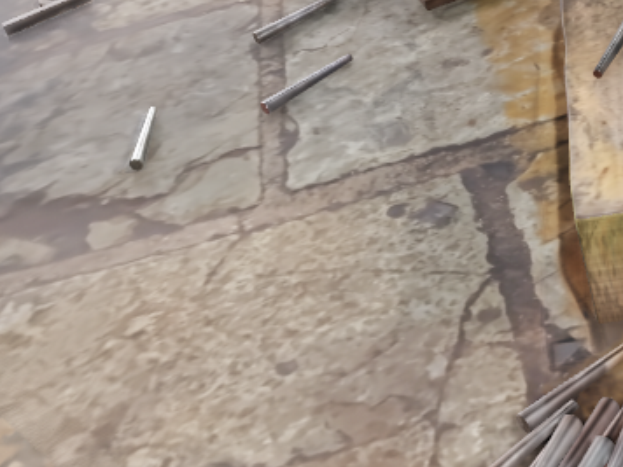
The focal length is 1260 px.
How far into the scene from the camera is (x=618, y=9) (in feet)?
4.66

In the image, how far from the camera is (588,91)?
1306 mm

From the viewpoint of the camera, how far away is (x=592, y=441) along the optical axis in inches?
42.38

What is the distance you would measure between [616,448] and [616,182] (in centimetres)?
26.6

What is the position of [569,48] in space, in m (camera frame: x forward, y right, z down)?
(1.387, 0.286, -0.206)

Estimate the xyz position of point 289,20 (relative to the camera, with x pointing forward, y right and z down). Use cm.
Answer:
(194.9, -3.1, -32.5)

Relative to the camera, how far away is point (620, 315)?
1212 mm

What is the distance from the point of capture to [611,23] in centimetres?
140.0

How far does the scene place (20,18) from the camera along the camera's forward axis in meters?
2.26

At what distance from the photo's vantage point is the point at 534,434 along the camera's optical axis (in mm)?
1111

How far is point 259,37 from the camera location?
193.1 centimetres

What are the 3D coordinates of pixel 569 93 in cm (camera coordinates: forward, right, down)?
(131.4, 27.1, -14.8)

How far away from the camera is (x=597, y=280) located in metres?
1.19
